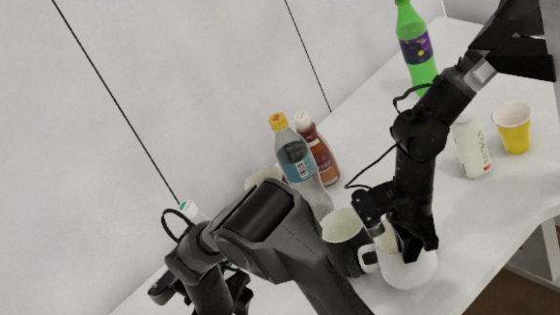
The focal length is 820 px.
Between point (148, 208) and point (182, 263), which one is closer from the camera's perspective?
point (182, 263)

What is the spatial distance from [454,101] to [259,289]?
1.823 feet

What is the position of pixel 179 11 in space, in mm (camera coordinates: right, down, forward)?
(-179, -260, 1480)

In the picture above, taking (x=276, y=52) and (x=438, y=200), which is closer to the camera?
(x=438, y=200)

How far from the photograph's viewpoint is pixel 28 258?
4.661 ft

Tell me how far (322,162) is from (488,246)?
1.219 ft

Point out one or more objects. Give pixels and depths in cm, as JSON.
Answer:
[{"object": "white milk bottle", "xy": [471, 162], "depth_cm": 145.2}, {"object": "green soda bottle", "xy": [413, 58], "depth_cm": 163.5}]

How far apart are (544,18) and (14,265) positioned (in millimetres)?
973

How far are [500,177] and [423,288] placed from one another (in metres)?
0.275

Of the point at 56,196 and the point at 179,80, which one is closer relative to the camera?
the point at 56,196

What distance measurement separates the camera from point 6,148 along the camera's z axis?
1342 mm

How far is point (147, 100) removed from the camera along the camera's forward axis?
148.7 cm

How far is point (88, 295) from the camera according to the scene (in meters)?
1.519

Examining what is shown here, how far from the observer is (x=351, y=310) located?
0.924 meters

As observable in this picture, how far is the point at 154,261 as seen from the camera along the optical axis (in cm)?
159.4

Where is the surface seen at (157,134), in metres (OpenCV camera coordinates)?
(-0.224, -0.041, 1.520)

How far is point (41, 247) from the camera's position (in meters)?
1.431

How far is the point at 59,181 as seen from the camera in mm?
1419
